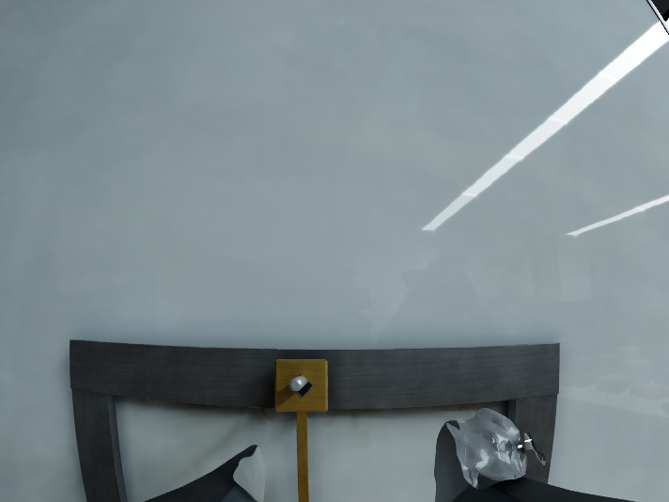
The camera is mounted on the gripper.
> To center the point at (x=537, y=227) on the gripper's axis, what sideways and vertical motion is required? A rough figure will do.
12 cm right, 8 cm up.
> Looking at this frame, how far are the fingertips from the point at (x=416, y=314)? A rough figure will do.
11 cm.
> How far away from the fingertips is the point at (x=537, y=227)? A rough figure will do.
18 cm.
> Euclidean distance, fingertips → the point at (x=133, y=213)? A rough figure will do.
19 cm.
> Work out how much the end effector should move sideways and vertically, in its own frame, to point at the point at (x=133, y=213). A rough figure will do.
13 cm left, 9 cm up.
